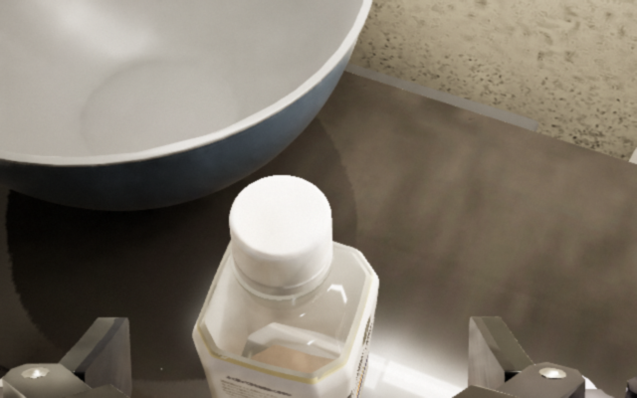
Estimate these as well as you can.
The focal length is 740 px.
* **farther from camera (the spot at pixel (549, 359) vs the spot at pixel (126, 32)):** the spot at pixel (126, 32)
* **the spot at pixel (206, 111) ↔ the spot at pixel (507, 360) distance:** 40.1 centimetres
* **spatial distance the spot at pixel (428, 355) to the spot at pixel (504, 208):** 11.8 centimetres
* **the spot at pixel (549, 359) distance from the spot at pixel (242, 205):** 26.8 centimetres
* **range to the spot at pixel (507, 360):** 15.5 centimetres
